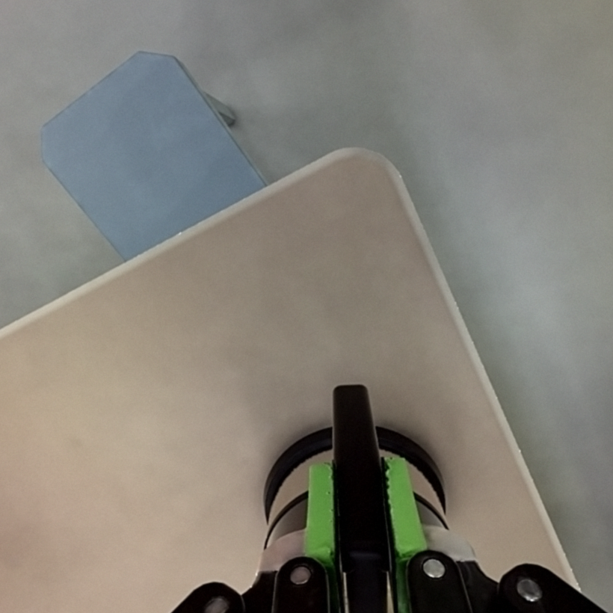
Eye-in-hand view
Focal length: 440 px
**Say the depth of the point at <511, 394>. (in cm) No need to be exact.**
~120 centimeters

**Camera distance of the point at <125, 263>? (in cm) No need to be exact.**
~22 centimeters

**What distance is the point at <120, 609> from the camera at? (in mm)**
~288 millimeters

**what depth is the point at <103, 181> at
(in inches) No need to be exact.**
~27 inches

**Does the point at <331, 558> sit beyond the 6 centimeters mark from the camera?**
Yes

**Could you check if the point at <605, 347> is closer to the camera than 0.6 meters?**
No

